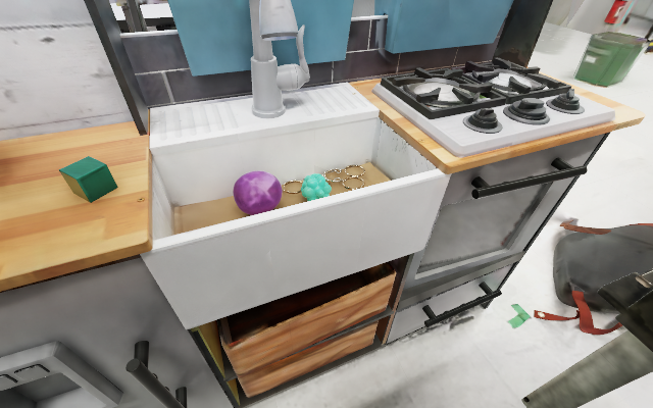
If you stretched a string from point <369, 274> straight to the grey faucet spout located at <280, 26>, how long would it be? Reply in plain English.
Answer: 48.5 centimeters or so.
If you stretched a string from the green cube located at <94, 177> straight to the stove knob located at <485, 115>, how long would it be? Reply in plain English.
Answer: 45.0 centimeters or so.
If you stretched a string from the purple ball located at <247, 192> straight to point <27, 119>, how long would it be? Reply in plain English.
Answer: 28.5 centimeters or so.
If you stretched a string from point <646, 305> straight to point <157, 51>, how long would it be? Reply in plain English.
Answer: 52.6 centimeters or so.
